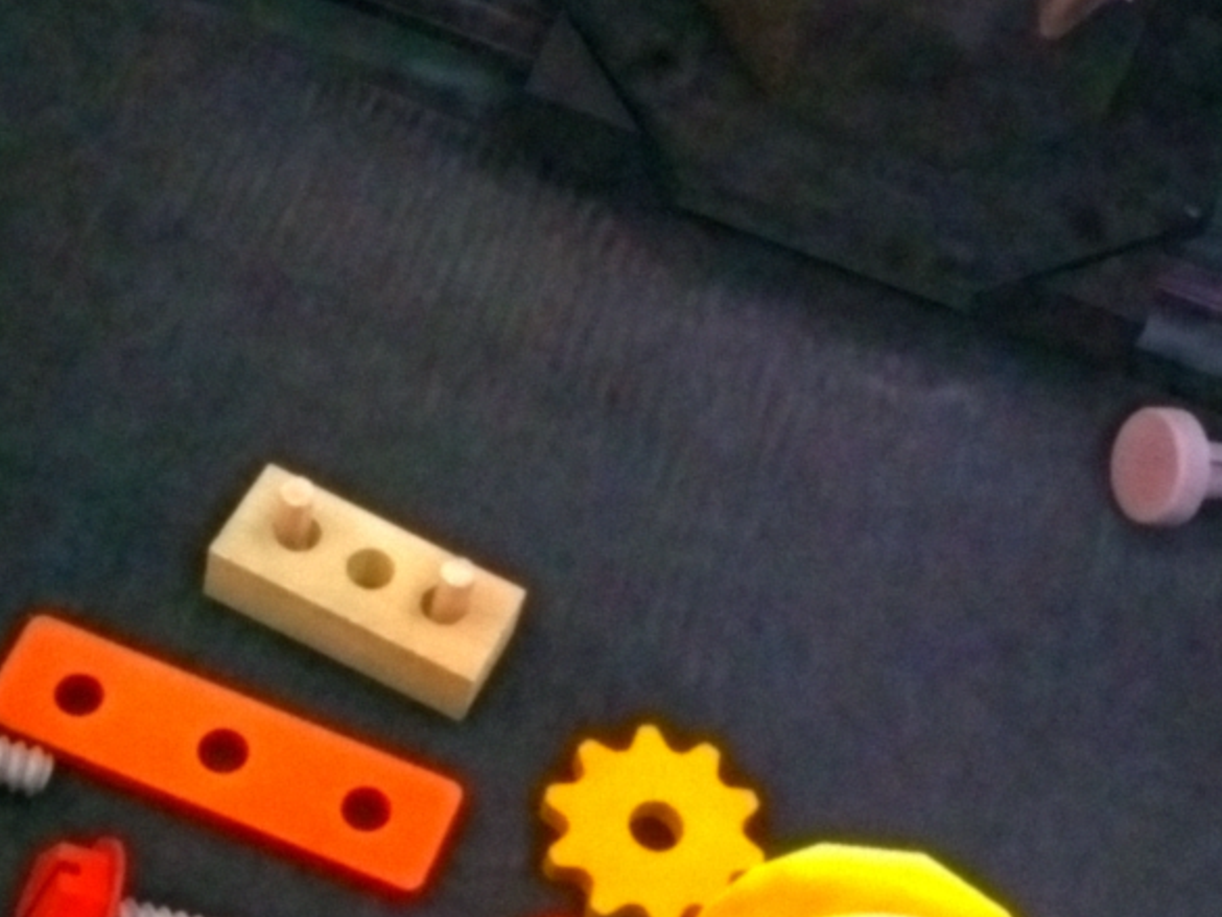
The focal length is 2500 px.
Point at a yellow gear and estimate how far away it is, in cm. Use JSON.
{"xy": [611, 863], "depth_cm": 58.8}
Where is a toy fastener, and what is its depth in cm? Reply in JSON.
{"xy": [1147, 473], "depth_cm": 68.4}
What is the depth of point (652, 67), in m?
0.70
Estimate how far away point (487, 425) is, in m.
0.66
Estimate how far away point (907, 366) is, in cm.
70.8
